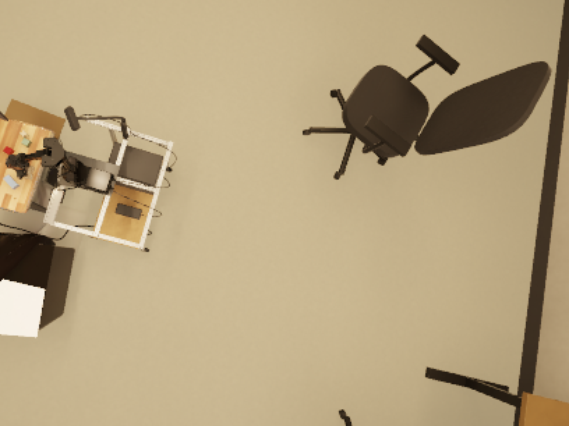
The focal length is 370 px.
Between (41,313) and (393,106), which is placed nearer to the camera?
(41,313)

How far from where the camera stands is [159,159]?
1.773 m

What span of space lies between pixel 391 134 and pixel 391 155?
274 millimetres

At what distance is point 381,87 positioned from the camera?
2.279 m

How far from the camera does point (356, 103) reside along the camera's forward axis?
220.6 centimetres

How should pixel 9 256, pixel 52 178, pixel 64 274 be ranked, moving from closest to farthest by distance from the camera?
pixel 9 256 < pixel 52 178 < pixel 64 274

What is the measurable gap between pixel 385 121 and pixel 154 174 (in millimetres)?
1358

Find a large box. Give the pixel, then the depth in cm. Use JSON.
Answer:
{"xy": [35, 276], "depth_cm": 149.5}

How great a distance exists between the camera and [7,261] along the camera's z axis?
143.5 centimetres

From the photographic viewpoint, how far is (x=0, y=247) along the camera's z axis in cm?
143.0

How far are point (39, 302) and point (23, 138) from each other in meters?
0.752

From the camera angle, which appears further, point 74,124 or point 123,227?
point 123,227

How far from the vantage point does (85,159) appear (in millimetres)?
1561

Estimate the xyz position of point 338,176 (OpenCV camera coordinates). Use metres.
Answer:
(0.346, -0.252, 2.601)

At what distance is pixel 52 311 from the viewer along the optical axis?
1.667 meters

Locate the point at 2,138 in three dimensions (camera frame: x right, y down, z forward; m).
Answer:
(-1.265, -0.339, 1.465)

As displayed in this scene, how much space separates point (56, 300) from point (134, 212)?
23.88 inches

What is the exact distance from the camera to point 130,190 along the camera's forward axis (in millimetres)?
1983
